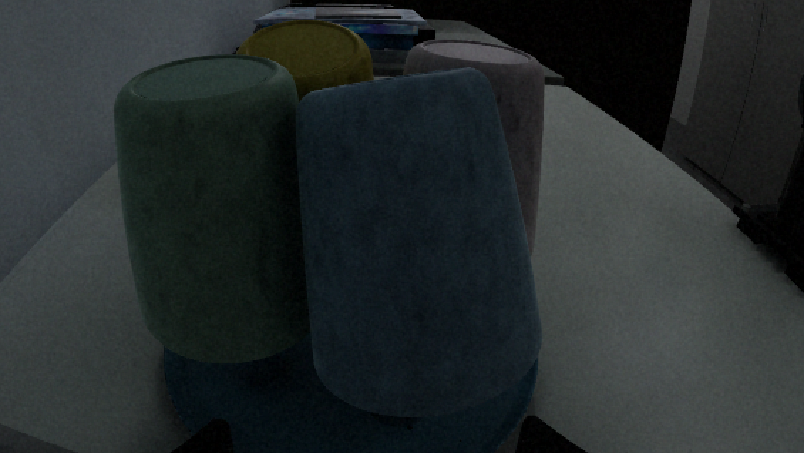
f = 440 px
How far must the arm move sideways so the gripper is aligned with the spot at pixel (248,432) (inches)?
2.0 in to the left
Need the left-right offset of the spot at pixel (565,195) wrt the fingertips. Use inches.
6.6 in to the right
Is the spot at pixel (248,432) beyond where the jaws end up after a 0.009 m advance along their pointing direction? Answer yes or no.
Yes
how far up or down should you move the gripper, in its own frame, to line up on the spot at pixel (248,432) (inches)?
0.6 in down
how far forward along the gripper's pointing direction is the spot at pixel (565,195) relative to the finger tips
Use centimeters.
Around 22.3 cm
